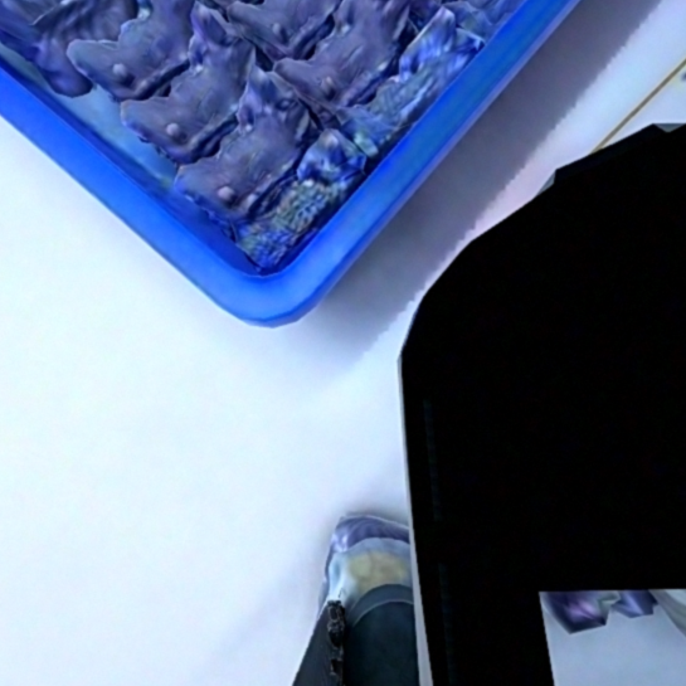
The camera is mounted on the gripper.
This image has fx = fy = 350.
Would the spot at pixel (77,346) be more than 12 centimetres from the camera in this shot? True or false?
True
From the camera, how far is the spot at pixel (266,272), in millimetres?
~145 millimetres
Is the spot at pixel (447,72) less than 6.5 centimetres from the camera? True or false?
False
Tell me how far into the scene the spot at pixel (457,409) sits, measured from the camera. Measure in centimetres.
~1.8 centimetres
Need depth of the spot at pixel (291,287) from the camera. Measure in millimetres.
~99 millimetres
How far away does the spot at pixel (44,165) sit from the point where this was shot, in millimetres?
~168 millimetres
